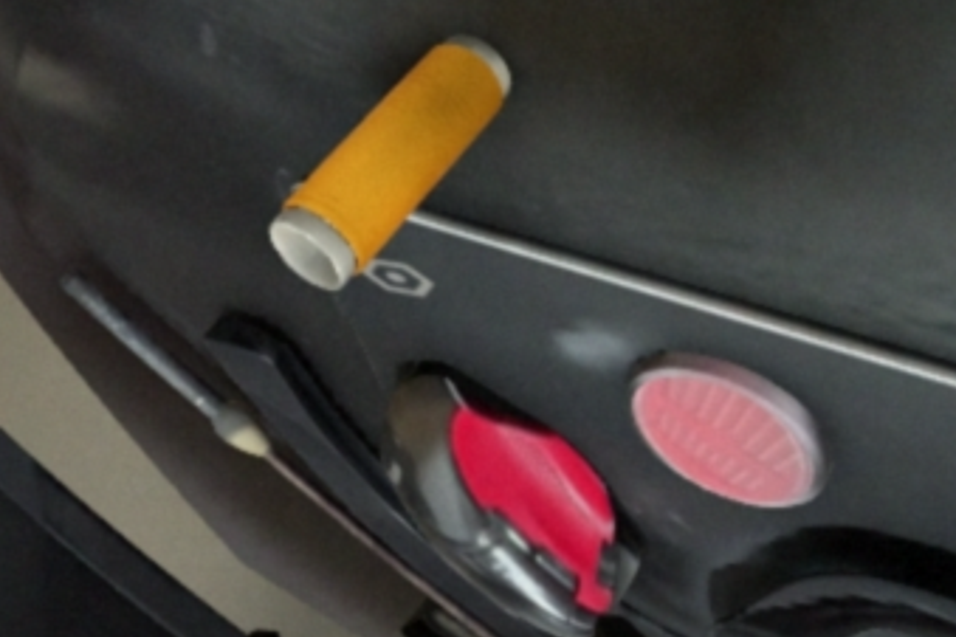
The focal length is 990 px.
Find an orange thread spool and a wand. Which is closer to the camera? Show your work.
Orange thread spool: pixel (463, 91), depth ≈ 18.8 cm
Wand: pixel (229, 421), depth ≈ 45.2 cm
Comparison: 18.8 < 45.2
Answer: orange thread spool
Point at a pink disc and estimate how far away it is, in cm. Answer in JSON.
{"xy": [692, 410], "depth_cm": 22.6}
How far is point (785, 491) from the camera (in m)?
0.227
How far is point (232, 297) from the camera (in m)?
0.386
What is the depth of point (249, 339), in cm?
37.5
